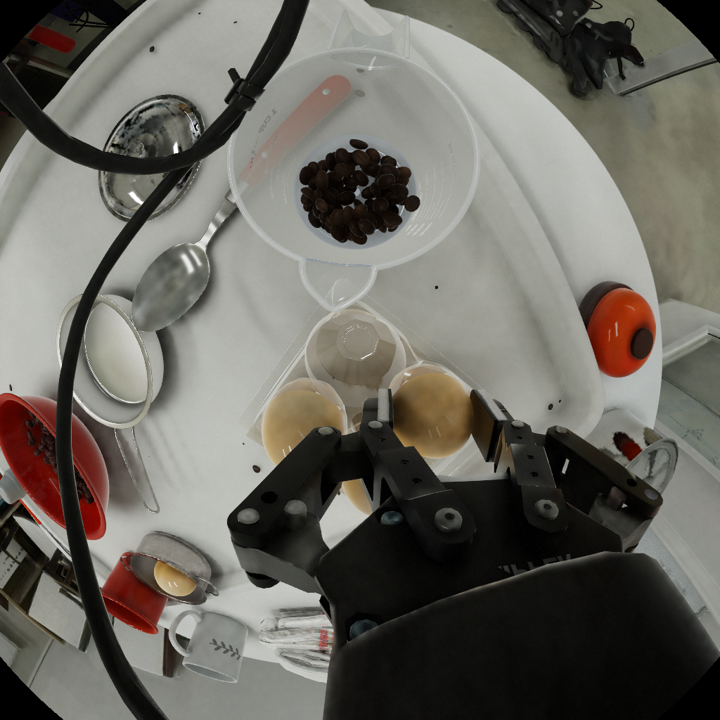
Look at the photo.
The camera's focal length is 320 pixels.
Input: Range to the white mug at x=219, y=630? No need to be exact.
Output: 12 inches
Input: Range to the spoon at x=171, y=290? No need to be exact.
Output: 7 inches
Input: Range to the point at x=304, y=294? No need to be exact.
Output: 7 inches
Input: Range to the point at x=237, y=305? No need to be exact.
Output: 7 inches
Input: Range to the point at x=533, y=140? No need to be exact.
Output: 6 inches
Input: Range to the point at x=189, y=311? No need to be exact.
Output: 7 inches
